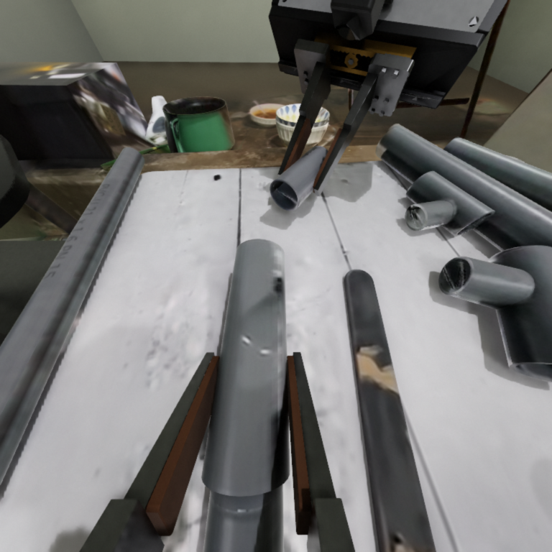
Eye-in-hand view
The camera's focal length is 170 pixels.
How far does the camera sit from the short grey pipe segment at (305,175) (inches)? 5.3 in
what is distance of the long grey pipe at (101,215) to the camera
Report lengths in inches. 5.6 in
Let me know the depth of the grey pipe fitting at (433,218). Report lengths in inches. 5.6 in
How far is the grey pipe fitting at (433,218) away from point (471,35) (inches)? 4.0 in
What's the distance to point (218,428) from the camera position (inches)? 2.4 in
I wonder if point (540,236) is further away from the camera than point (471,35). Yes
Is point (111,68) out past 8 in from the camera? Yes
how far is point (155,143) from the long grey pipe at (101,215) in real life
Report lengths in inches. 24.7 in
